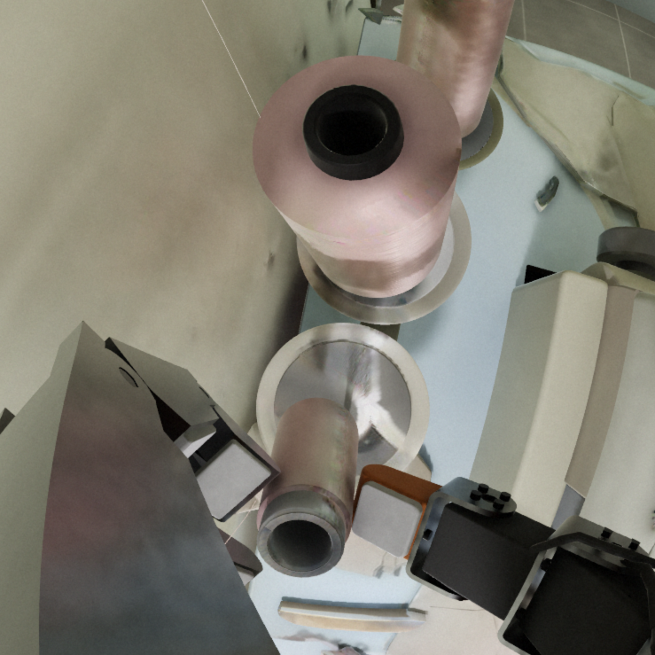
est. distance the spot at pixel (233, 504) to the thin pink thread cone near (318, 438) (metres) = 0.052
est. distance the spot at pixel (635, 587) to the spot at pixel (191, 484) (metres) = 0.112
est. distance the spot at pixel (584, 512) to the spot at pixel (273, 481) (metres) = 0.220
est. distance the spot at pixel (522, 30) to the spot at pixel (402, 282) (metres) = 1.539
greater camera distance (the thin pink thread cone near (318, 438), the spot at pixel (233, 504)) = thin pink thread cone near (318, 438)
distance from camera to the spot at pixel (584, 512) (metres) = 0.216
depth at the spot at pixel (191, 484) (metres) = 0.051
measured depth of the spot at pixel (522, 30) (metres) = 1.101
